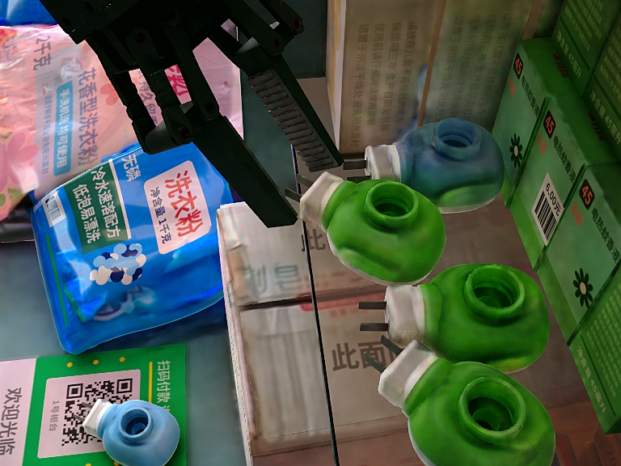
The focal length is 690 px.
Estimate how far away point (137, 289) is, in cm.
62.7
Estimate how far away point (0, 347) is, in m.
0.654
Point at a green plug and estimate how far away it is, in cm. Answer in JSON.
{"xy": [376, 225], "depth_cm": 35.2}
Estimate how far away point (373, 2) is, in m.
0.342
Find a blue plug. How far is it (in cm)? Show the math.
Position in the image: (158, 434)
Endpoints: (86, 431), (180, 433)
Size in pixels = √((180 - 86)² + (433 - 431)²) = 94 px
Actual size ≈ 8.0 cm
Distance = focal length × actual size / size in pixels = 690 × 8.0 / 94 = 58.7 cm
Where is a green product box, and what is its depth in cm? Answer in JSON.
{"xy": [574, 270], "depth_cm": 33.5}
